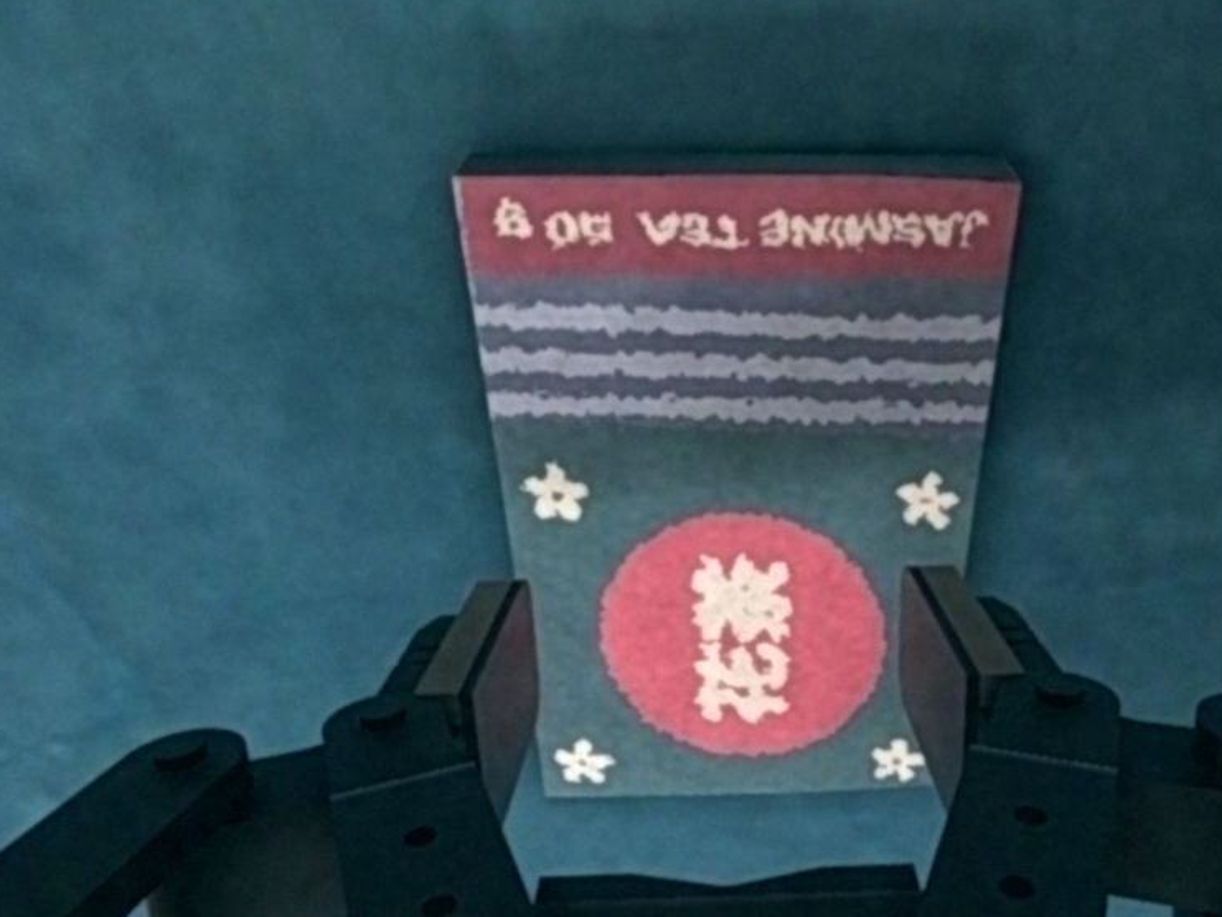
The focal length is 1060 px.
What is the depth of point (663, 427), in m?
0.202
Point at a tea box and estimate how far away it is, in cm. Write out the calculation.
Location: (833, 444)
Edge pixels: (499, 473), (977, 477)
Size in pixels = sqrt((977 - 499)**2 + (477 - 473)**2) = 478 px
True size ~ 9.4 cm
Depth = focal length * true size / size in pixels = 1060 * 9.4 / 478 = 20.8 cm
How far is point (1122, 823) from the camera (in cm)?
10.6
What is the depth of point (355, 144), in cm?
19.0
